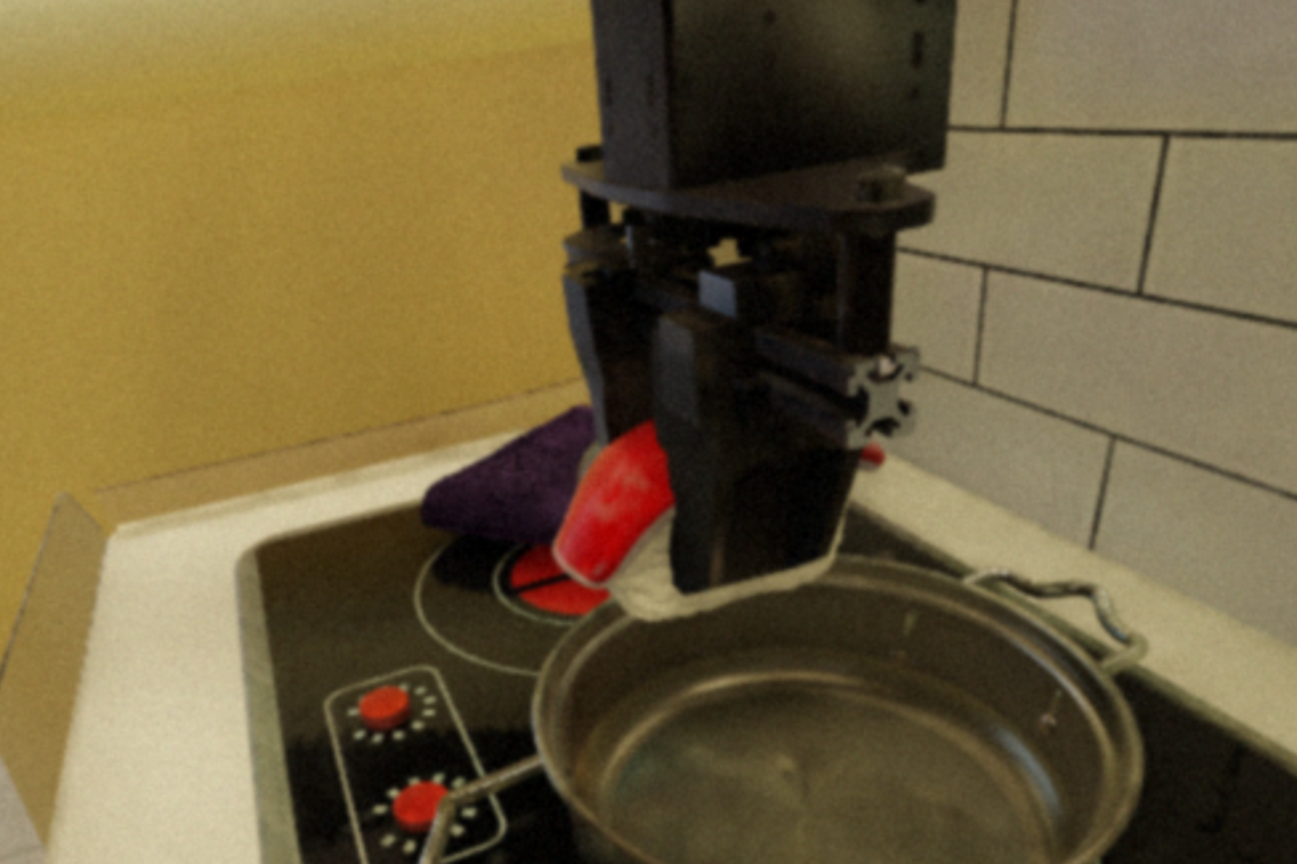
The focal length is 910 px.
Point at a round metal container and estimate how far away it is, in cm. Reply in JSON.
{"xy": [971, 743], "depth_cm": 18.5}
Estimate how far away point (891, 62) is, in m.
0.13
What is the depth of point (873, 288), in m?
0.10
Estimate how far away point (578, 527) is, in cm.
15.8
